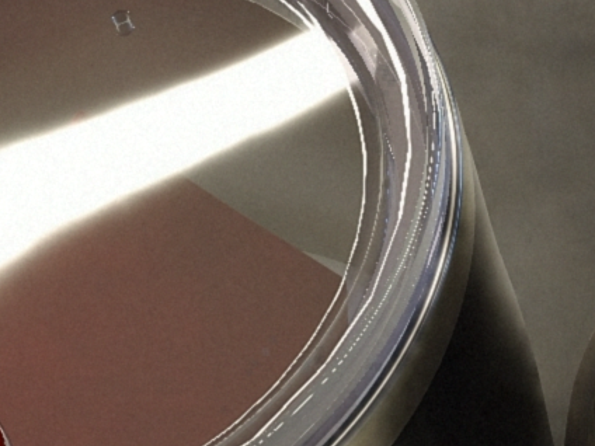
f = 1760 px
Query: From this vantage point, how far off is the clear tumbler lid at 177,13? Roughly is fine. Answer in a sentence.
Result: That's 17 cm.
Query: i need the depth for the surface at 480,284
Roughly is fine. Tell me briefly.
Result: Close to 15 cm.
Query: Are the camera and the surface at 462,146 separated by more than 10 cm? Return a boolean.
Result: true
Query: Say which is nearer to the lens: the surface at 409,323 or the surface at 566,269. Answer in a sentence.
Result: The surface at 409,323 sits closer.
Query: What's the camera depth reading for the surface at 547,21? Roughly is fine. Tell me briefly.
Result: About 30 cm.
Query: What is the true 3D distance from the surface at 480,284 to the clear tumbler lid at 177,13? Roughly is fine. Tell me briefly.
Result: About 4 cm.
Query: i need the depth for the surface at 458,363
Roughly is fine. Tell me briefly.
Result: Maybe 15 cm.
